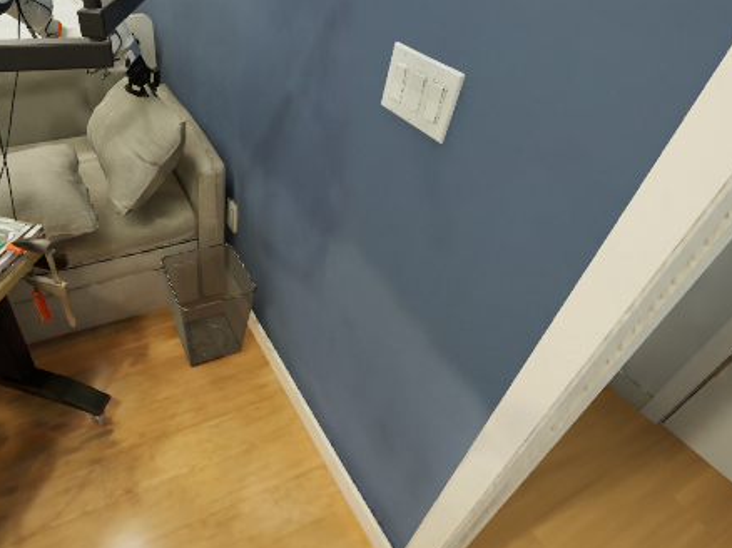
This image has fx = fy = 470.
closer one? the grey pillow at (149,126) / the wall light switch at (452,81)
the wall light switch

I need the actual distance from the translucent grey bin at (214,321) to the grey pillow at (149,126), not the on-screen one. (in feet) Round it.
2 ft

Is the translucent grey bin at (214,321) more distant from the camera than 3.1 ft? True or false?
true

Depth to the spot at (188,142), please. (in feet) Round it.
5 ft

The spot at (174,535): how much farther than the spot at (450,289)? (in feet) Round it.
1 ft

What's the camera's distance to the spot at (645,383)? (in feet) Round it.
6 ft

